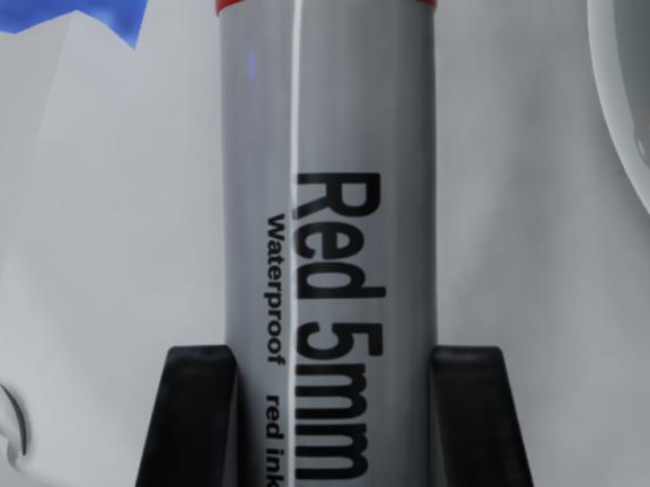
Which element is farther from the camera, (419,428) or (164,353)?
(164,353)

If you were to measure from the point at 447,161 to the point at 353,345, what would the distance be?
76 mm

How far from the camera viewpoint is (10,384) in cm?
16.3

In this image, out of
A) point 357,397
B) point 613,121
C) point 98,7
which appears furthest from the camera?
point 98,7

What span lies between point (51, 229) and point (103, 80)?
0.087ft

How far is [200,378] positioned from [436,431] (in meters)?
0.02

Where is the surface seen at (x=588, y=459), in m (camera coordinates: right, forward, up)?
(0.046, 0.166, -0.038)

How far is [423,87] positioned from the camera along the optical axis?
0.09 meters

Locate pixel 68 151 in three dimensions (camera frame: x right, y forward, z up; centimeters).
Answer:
(-4.2, 15.7, 1.5)

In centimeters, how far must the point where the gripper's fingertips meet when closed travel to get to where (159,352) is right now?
6.9

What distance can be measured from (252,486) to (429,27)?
0.05m

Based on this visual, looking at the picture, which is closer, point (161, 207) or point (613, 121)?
point (613, 121)

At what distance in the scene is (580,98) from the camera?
157mm

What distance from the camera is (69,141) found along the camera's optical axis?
0.514ft

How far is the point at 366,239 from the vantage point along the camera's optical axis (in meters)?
0.09

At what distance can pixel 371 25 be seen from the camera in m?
0.09

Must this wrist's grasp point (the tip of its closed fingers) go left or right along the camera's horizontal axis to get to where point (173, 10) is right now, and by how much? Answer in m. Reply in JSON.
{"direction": "left", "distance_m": 0.026}

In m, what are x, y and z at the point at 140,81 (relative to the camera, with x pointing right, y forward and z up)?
(-0.030, 0.155, 0.027)

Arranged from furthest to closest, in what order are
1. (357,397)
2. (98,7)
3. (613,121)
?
(98,7), (613,121), (357,397)

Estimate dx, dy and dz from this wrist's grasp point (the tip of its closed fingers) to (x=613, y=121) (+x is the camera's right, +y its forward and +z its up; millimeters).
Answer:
(36, 23, 34)

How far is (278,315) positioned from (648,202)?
59 millimetres

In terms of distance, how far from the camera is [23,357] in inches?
6.38

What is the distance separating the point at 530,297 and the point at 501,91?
35 millimetres

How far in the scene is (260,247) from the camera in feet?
0.29

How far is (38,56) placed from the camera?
0.15 meters

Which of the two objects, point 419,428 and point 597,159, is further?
point 597,159

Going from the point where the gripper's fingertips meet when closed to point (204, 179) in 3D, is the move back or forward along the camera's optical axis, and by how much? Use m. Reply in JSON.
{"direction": "forward", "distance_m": 0.059}
